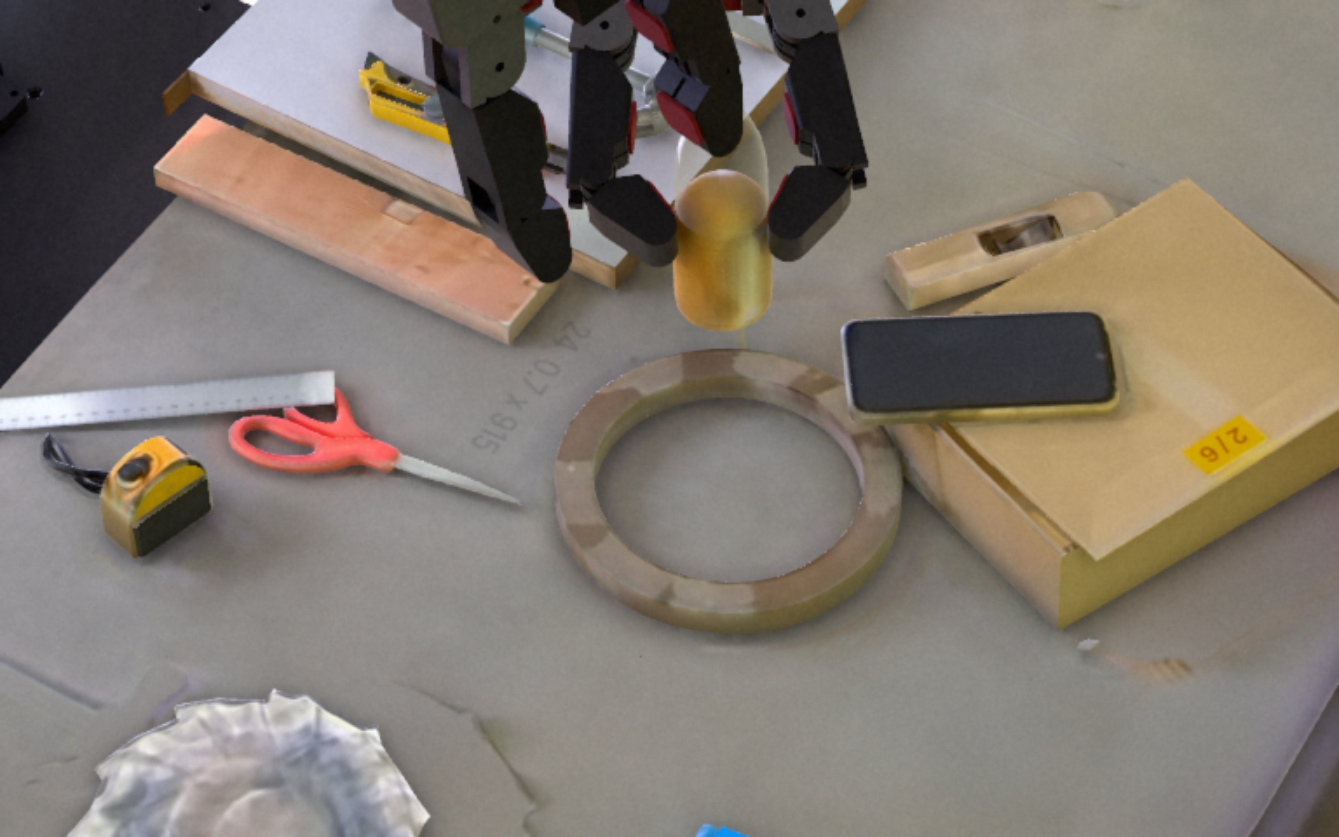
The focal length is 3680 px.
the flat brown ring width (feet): 0.7
